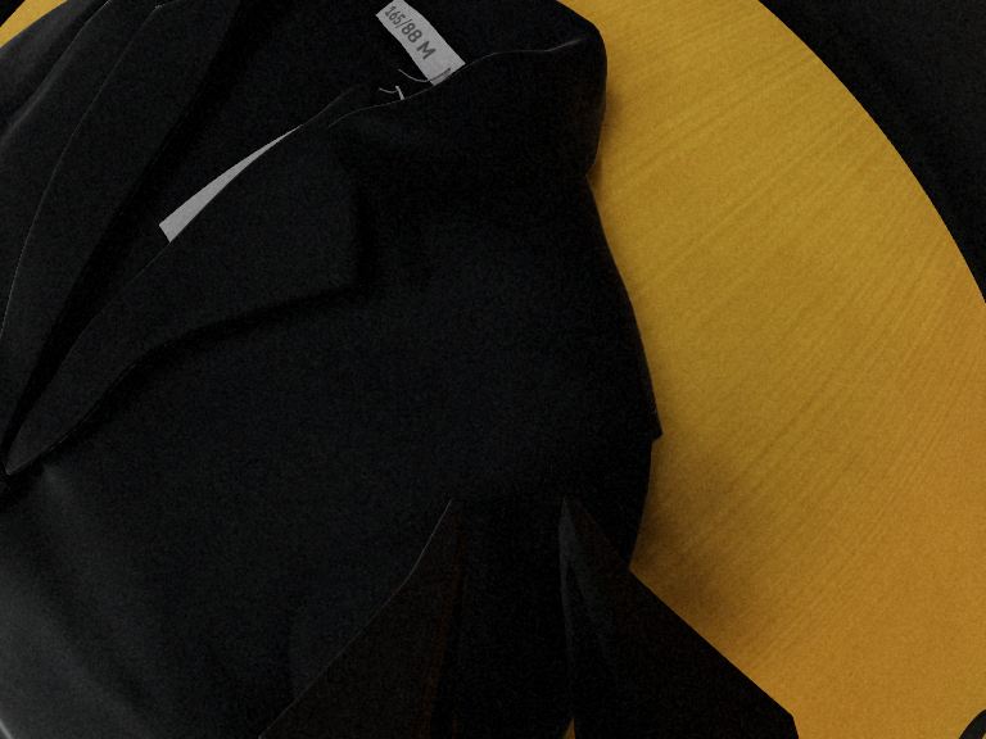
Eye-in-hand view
Which is nearer to the fingers' tips: point (7,434) or point (812,440)?
point (812,440)

Is the pointing axis of your fingers within 3.7 centimetres of point (632,198)? True or false?
false

Along the direction of approach, how far does point (632,198) lie ahead of the tips?
approx. 10.4 centimetres

